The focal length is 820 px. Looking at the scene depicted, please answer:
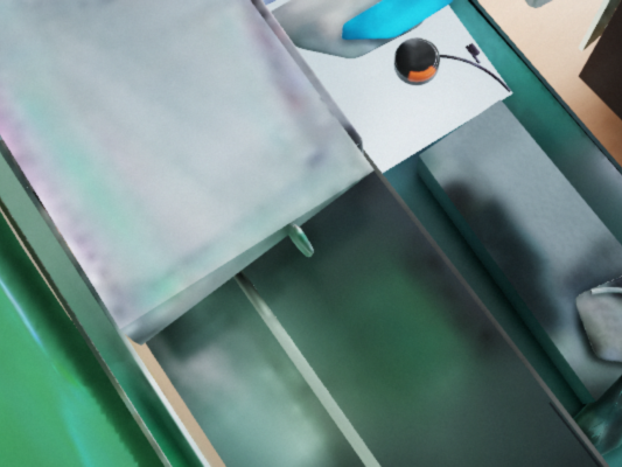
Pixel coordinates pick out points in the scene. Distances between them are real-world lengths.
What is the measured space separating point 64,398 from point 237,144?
24.0 centimetres

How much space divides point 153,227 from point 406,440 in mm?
279

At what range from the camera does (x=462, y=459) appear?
2.275ft

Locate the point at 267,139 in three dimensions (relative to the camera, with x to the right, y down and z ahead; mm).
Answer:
(-36, -78, 683)

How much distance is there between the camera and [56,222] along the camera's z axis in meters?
0.653

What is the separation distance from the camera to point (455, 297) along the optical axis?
72.8 cm

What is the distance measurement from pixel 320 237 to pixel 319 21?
0.485 metres

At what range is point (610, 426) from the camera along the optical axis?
962 millimetres

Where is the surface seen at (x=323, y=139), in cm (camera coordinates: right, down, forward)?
(1.1, -7.8, 68.6)

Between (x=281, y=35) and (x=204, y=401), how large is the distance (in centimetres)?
32.8

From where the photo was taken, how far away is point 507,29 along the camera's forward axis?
1.944m

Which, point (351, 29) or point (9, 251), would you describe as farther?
point (351, 29)

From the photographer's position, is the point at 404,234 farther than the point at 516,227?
No

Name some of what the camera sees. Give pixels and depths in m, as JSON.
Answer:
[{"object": "long grey box", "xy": [495, 210], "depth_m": 1.008}]

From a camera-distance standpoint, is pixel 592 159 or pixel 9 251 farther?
pixel 592 159

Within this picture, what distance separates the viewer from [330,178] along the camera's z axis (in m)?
0.676

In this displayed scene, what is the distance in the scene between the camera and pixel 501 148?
1.028m

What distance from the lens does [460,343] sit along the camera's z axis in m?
0.718
